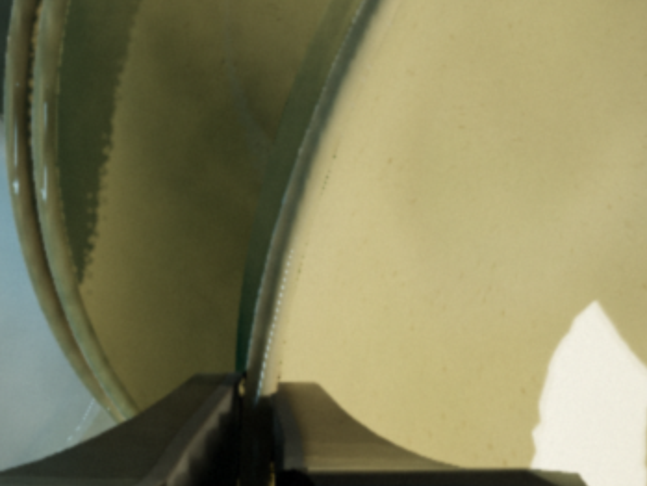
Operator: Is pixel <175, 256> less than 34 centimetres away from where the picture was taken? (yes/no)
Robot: yes
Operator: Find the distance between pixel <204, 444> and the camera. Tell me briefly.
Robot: The estimated depth of pixel <204, 444> from the camera is 11.9 centimetres.
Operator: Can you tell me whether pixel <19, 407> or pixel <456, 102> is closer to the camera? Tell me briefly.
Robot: Of pixel <456, 102> and pixel <19, 407>, the one nearer the lens is pixel <456, 102>.
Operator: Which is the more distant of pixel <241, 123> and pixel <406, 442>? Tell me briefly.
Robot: For pixel <241, 123> versus pixel <406, 442>, the deeper object is pixel <241, 123>.
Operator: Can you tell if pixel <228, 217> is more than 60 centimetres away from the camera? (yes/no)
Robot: no
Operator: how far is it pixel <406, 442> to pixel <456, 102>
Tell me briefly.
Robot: Between pixel <406, 442> and pixel <456, 102>, the distance is 6.7 centimetres.
